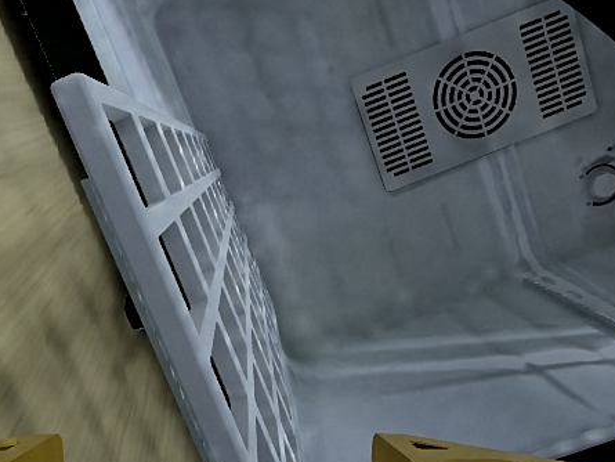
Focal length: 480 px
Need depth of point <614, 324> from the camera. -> Approx. 37.9 cm.
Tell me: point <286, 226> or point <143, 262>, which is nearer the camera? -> Point <143, 262>.
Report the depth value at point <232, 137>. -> Approx. 43.5 cm.
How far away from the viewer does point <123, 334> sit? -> Approx. 23.5 cm.
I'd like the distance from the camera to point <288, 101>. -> Approx. 43.9 cm.
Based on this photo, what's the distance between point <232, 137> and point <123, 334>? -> Approx. 24.4 cm.
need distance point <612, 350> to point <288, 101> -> Approx. 30.8 cm.
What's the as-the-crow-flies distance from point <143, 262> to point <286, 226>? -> Approx. 35.9 cm.
